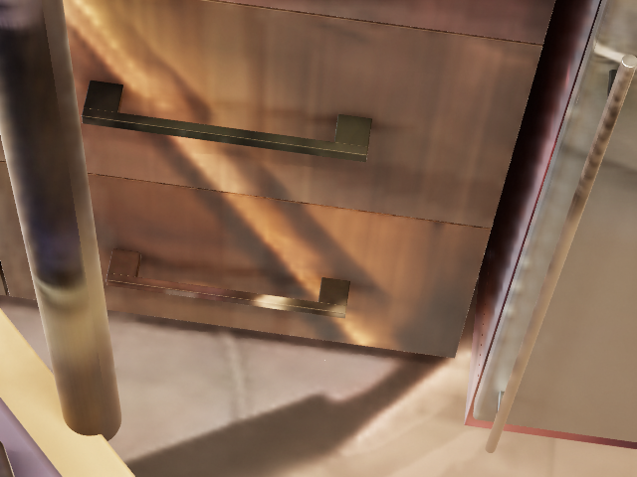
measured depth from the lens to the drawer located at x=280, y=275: 1.56 meters.
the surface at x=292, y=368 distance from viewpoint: 1.78 meters.
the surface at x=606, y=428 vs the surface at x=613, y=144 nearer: The surface at x=613, y=144.
